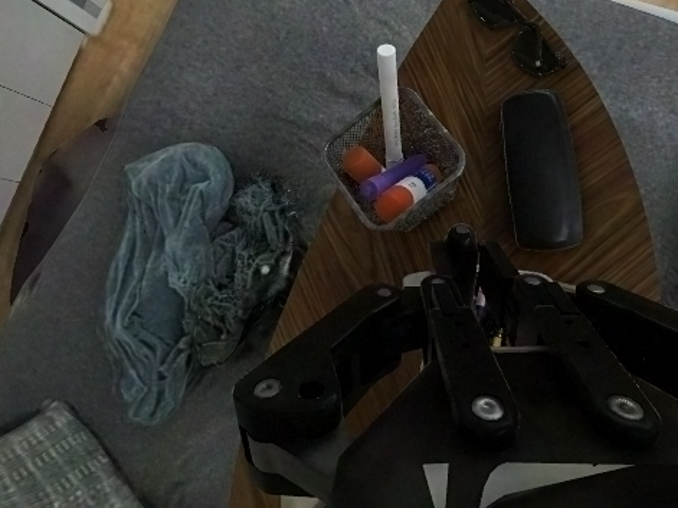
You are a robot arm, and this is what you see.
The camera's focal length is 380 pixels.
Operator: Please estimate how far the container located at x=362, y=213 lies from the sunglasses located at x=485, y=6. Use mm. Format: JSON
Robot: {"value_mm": 291}
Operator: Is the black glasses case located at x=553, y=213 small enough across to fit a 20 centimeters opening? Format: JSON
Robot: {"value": true}
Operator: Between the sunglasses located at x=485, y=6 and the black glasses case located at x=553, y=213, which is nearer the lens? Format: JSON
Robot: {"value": "black glasses case"}
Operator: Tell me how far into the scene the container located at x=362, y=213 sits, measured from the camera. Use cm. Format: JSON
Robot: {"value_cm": 30.8}
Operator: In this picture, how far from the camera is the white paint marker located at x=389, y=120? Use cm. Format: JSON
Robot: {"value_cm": 32.3}
